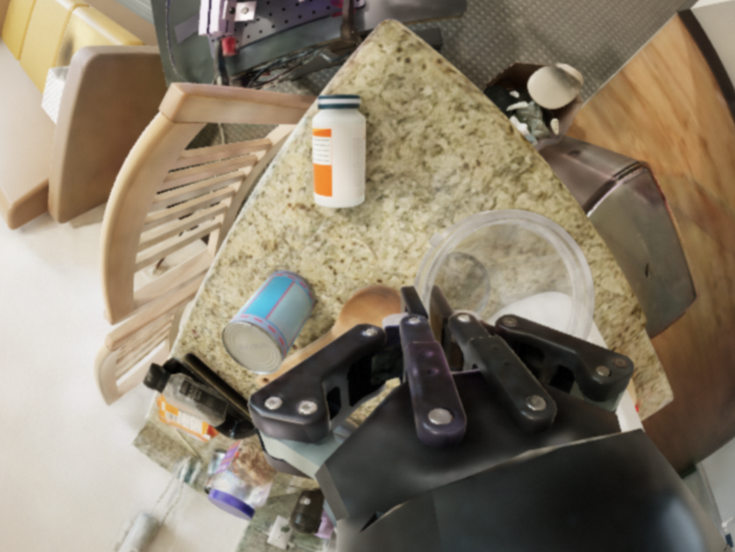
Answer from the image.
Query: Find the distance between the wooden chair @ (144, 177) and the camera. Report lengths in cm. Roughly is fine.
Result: Roughly 32 cm.
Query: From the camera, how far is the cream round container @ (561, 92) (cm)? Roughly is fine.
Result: Roughly 67 cm.
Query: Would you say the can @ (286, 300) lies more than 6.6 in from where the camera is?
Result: Yes.
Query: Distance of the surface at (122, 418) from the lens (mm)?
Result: Roughly 775 mm.
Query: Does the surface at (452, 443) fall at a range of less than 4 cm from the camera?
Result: No.
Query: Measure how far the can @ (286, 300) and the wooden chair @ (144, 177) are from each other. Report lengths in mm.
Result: Roughly 234 mm.
